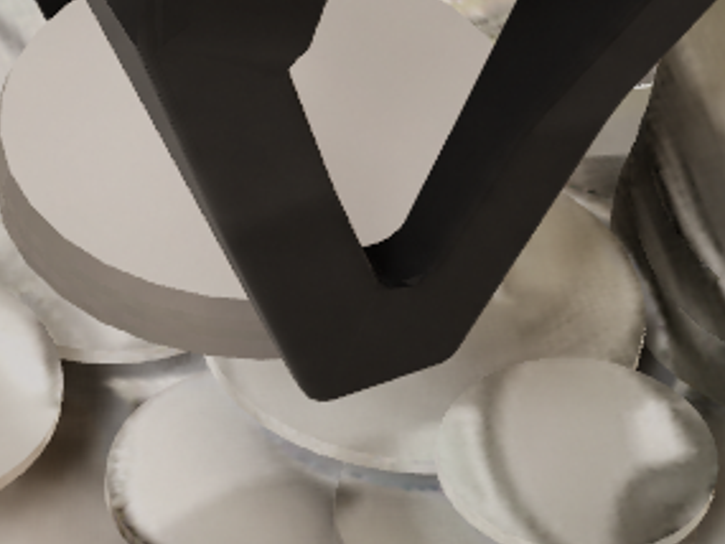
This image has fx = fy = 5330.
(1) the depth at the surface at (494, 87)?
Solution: 0.447 metres.
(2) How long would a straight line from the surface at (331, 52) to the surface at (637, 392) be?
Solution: 0.063 metres.
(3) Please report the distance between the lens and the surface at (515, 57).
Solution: 0.445 metres.
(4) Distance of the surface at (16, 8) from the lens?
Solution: 0.567 metres.
